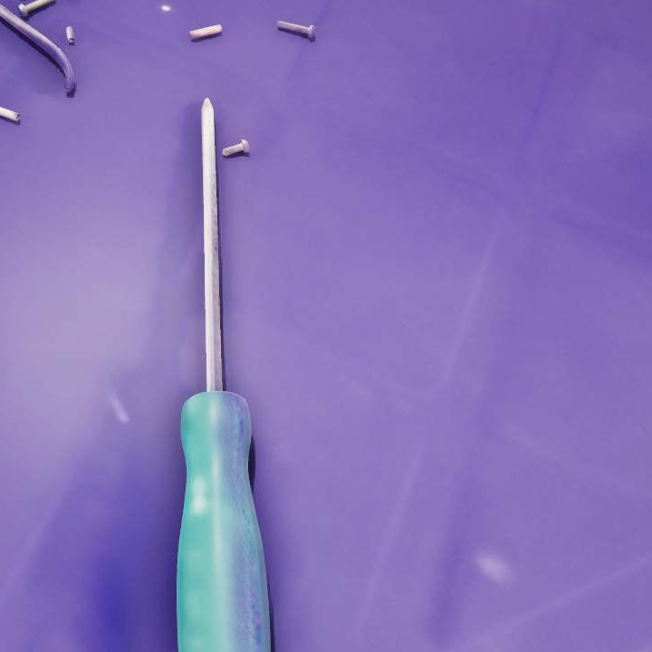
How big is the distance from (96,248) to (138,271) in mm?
18

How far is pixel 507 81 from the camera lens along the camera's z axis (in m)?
0.362

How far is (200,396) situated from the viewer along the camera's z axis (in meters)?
0.255

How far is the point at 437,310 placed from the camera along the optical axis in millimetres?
305

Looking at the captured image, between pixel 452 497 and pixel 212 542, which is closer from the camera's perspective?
pixel 212 542

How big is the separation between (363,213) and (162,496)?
13.6 centimetres

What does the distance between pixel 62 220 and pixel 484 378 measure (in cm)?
16.8

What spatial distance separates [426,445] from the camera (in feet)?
0.921

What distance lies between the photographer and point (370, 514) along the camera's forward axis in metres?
0.267

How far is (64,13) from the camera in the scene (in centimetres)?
34.3

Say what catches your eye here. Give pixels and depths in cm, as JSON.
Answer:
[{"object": "green handled screwdriver", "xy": [218, 632], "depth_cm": 21.8}]

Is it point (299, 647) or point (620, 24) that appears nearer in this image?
point (299, 647)

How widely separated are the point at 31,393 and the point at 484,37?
25.4 cm

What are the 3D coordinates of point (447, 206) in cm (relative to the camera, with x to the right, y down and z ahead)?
(4.9, -4.8, 32.7)

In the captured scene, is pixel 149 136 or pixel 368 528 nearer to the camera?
pixel 368 528

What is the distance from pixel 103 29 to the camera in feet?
1.123

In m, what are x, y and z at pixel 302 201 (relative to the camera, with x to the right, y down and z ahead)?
(-0.009, -0.049, 0.318)

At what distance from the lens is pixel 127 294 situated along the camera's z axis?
28.9 cm
